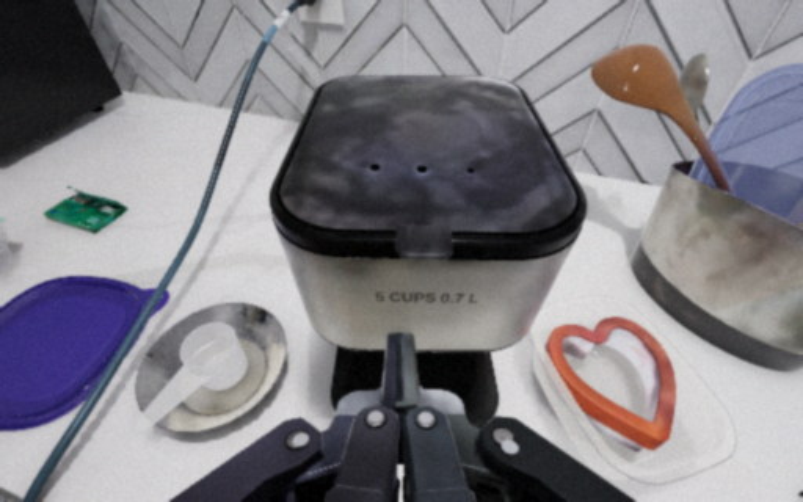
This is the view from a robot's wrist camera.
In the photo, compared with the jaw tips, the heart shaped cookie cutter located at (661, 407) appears lower.
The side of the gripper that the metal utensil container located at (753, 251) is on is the right.
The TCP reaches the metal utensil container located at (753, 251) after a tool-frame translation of 30cm to the right, 3cm down and 19cm forward.
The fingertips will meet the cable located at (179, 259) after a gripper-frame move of 24cm to the left, 7cm down and 27cm forward.
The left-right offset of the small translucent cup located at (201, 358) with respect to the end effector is 20cm to the left.
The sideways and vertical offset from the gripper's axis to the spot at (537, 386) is 13cm to the right and 17cm down.
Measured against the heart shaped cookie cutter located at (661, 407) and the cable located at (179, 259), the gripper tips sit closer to the heart shaped cookie cutter.
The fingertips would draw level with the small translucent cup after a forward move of 19cm.
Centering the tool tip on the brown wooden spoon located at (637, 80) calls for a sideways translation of 22cm to the right.
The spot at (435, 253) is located 4cm from the end effector's fingertips.
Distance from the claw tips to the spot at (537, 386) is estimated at 28cm.
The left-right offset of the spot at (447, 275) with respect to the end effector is 2cm to the right.
